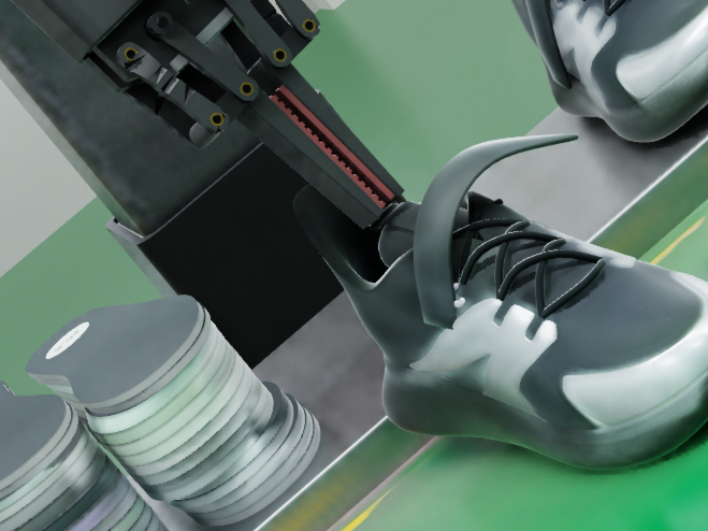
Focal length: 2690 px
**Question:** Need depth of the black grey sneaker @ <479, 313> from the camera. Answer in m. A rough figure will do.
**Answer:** 1.1

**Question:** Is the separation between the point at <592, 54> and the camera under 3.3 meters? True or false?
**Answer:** True.

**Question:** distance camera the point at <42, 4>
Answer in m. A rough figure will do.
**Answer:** 1.1

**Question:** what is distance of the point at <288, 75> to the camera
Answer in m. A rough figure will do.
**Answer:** 1.2

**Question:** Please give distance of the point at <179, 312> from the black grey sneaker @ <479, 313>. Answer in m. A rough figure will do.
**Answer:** 0.2

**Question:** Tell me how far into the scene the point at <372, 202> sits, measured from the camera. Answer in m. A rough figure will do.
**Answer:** 1.2

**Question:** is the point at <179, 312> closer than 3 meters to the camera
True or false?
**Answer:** True.

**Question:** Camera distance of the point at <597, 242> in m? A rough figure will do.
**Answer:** 1.3

